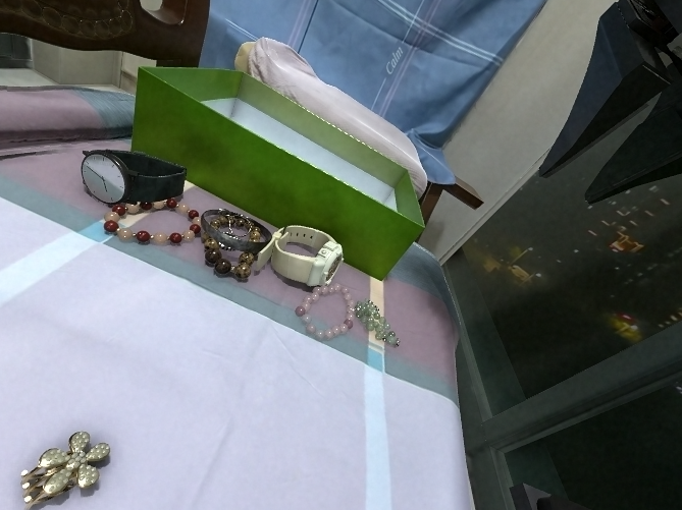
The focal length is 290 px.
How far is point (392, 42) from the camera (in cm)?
92.2
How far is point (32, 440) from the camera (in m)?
0.106
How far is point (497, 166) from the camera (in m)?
1.102
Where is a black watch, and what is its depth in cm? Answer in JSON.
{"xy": [158, 174], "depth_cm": 24.3}
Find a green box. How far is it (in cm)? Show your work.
Pixel: (228, 140)
Endpoints: (136, 84), (419, 234)
Size in pixels = √((419 − 136)² + (234 − 84)²) = 320 px
Real size ≈ 27.2 cm
Distance from the camera = focal length × real size / size in pixels = 290 × 27.2 / 320 = 24.6 cm
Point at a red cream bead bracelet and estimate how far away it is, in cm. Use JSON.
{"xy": [171, 204], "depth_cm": 23.0}
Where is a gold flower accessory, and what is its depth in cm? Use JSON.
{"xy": [58, 459], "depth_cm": 9.6}
